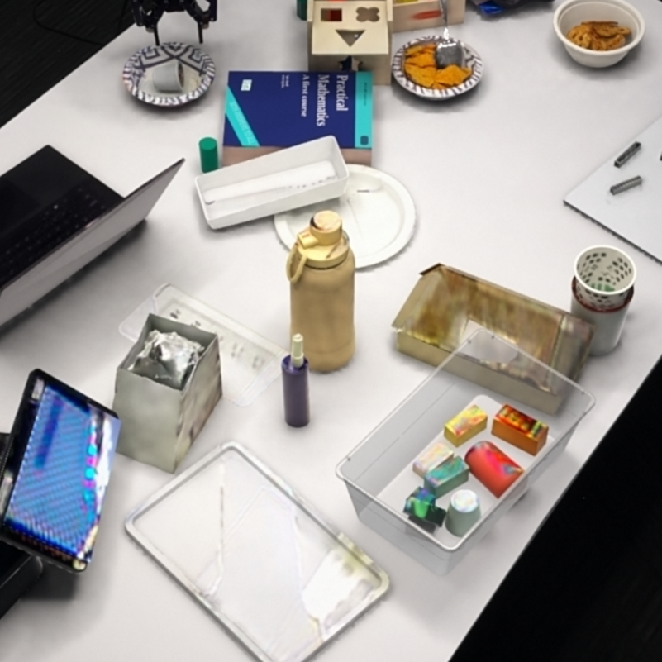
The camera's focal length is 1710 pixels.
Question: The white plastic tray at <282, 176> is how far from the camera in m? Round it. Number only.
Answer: 2.7

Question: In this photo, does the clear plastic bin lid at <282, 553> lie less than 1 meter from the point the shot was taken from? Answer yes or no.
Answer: no

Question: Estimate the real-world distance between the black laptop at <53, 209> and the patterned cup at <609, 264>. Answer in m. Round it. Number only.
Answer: 0.9

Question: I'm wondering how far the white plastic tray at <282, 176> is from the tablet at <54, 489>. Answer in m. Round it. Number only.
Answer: 0.7

